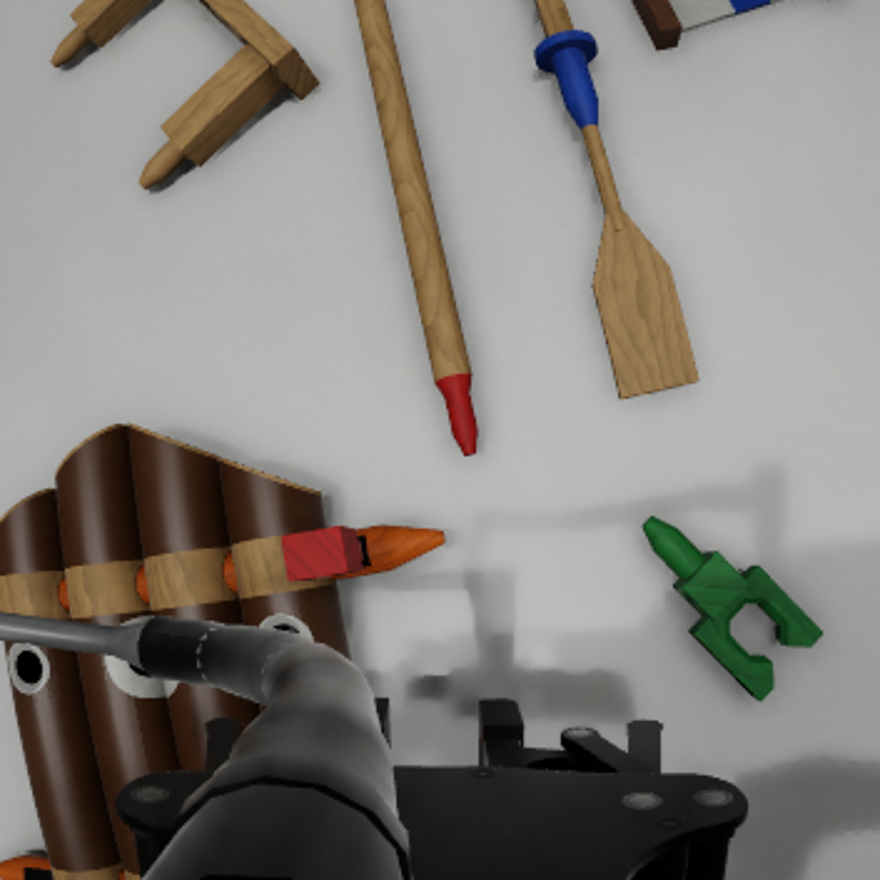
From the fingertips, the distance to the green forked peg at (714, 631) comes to 9.3 cm.
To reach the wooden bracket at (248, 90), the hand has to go left.
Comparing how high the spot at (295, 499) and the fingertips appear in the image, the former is higher.
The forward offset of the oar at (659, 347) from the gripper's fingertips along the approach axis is 6.5 cm.
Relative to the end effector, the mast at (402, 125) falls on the left.
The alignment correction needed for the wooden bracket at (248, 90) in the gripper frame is 6.9 cm to the left and 19.1 cm up.
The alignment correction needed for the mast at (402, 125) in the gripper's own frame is 1.2 cm to the left and 17.4 cm up.
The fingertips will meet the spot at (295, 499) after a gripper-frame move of 4.0 cm to the left, 5.0 cm up and 5.1 cm forward.
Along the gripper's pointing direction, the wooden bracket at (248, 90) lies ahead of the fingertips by 7.9 cm.
